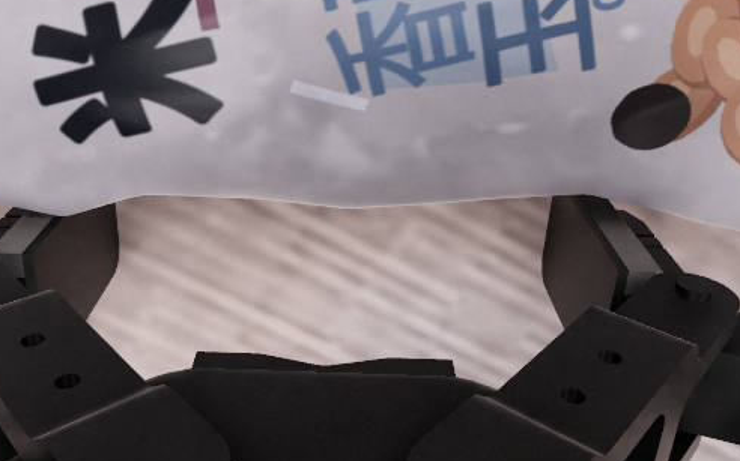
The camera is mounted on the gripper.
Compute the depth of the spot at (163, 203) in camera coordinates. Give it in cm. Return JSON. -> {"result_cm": 14.8}
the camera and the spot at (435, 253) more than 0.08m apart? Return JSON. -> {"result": true}
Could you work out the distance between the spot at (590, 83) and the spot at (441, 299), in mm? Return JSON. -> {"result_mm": 65}
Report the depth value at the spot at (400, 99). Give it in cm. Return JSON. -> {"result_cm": 10.4}
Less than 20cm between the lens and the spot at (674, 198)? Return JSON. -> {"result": true}
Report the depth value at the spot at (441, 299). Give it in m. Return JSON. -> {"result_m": 0.159}
